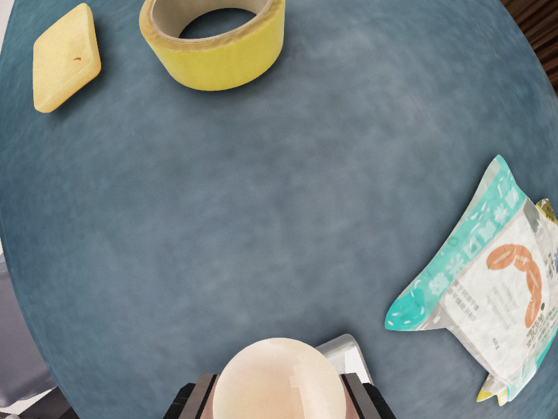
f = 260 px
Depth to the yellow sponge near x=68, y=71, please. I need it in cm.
15.4 cm
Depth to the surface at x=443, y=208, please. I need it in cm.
18.1 cm
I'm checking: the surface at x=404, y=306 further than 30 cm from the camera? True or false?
False
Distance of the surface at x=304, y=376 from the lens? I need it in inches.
2.7 in
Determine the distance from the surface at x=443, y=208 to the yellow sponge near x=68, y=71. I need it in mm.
332 mm
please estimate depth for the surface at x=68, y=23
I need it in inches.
6.2 in
